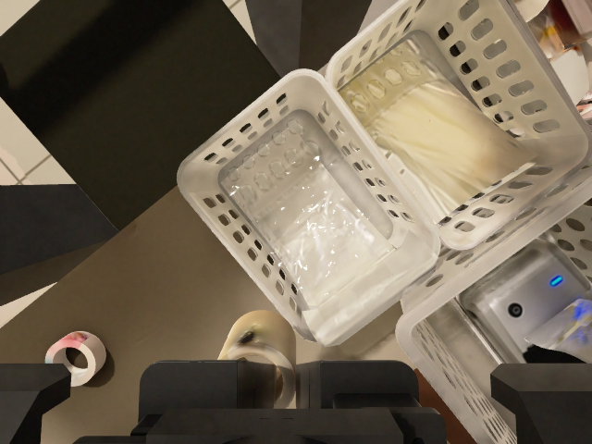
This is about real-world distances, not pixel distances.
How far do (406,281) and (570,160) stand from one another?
0.144 metres

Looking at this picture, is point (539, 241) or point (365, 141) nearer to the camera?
point (365, 141)

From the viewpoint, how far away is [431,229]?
0.221 meters

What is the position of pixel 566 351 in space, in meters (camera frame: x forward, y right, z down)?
(0.211, 0.177, 0.084)

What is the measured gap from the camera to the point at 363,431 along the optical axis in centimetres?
6.1

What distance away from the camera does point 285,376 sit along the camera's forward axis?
0.149 m

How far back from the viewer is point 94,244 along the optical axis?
1.978 feet

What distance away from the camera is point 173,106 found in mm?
555

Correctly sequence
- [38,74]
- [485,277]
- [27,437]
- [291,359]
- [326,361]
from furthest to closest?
[38,74], [485,277], [291,359], [326,361], [27,437]

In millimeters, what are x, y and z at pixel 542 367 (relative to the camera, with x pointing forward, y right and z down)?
(88, 67, 40)

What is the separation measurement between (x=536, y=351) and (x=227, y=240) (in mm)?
257

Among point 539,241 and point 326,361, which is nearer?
point 326,361

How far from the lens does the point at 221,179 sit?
29.2 centimetres

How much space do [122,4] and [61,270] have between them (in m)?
0.478

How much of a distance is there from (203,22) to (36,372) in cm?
59.2

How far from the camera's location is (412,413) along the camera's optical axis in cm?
7.7

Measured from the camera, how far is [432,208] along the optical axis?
267mm
